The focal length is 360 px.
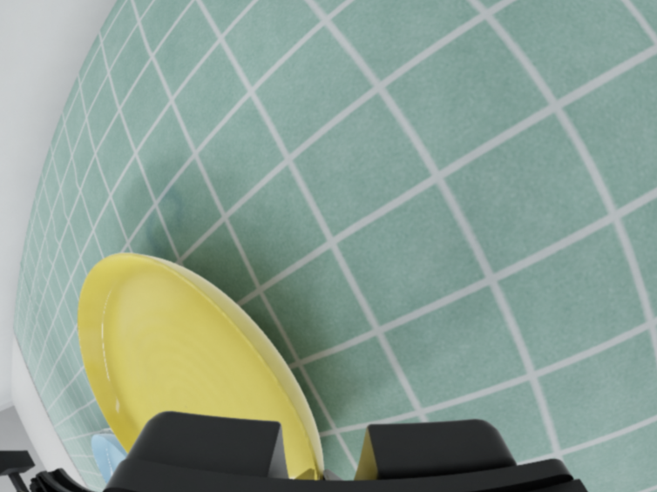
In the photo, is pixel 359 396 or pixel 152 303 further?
pixel 152 303

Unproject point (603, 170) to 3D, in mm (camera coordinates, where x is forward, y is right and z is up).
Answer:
(88, 85, 25)

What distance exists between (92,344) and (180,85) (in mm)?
172

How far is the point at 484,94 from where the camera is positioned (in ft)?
0.338

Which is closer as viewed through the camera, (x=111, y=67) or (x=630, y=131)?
(x=630, y=131)

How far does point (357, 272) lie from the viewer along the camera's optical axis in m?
0.136

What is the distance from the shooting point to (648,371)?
3.31 inches

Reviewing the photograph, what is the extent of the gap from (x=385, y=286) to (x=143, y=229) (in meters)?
0.159

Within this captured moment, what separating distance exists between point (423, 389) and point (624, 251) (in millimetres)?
90

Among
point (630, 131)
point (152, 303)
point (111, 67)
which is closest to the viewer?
point (630, 131)

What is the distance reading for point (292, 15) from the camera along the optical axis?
0.432ft

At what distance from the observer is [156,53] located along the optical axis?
0.581 ft

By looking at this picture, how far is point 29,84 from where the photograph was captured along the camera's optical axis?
0.208 meters

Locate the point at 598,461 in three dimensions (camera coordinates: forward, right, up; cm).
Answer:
(9.4, 10.6, -8.1)

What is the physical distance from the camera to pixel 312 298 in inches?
5.83

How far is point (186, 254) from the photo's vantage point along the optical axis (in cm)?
18.7

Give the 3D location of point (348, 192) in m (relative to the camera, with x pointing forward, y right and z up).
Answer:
(0.133, 0.007, 0.020)

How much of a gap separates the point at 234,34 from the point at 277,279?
0.389ft

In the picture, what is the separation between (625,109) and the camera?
8.0cm

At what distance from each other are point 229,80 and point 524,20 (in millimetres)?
126

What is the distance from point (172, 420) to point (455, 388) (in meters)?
0.110

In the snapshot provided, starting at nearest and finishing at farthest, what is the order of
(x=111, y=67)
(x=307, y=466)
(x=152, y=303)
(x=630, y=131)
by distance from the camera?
(x=630, y=131), (x=307, y=466), (x=152, y=303), (x=111, y=67)

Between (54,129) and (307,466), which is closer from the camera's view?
(307,466)
